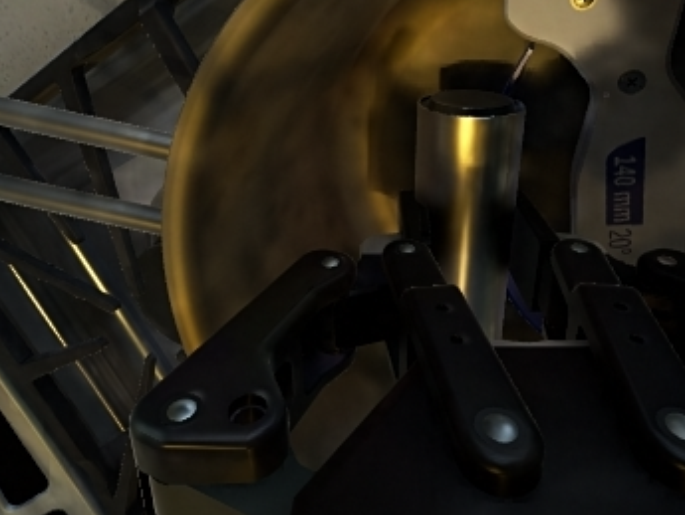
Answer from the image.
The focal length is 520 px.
- Estimate how far the surface at (177, 201) lies from the knife sharpener at (634, 168) in the physical scene.
A. 243 millimetres
B. 132 millimetres
C. 830 millimetres
D. 450 millimetres
- B
- the depth at the surface at (485, 444)?
A. 148 millimetres
B. 18 millimetres
C. 74 millimetres
D. 37 millimetres
- C
- Figure out whether the surface at (64, 164) or the surface at (457, 0) is nearer the camera.
A. the surface at (457, 0)
B. the surface at (64, 164)
- A
- How far is the knife sharpener at (634, 168) from me, looking through this camera?
A. 89 millimetres
B. 151 millimetres
- B
- how much further is the surface at (650, 241) than the surface at (177, 201) from the cam
A. 32 millimetres
B. 49 millimetres
C. 21 millimetres
- B
- Tell me how far into the scene the surface at (483, 36) sits, measured from the camera.
A. 159 millimetres
B. 299 millimetres
- A
- Tell me the distance from the camera to the surface at (533, 90).
A. 162 millimetres
B. 54 millimetres
C. 94 millimetres
- A
